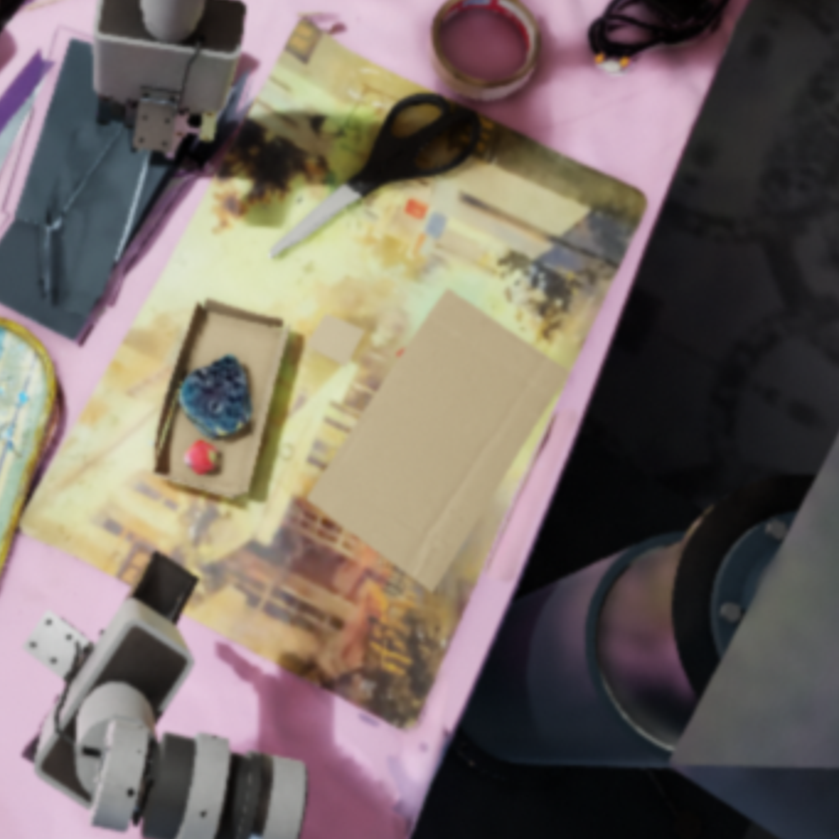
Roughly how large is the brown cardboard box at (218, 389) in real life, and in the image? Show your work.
Physical size ~ 14.2 cm
Endpoints: (194, 486), (240, 308)
Apparent size = sqrt((240 - 194)**2 + (486 - 308)**2) = 184 px
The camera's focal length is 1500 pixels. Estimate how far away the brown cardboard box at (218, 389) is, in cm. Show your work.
Depth = focal length * physical size / apparent size = 1500 * 14.2 / 184 = 115.8 cm
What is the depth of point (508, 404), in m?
1.17
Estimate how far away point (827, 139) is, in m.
2.05
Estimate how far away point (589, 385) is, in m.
1.19
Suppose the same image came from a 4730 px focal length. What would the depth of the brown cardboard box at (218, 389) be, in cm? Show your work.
Depth = focal length * physical size / apparent size = 4730 * 14.2 / 184 = 365.0 cm
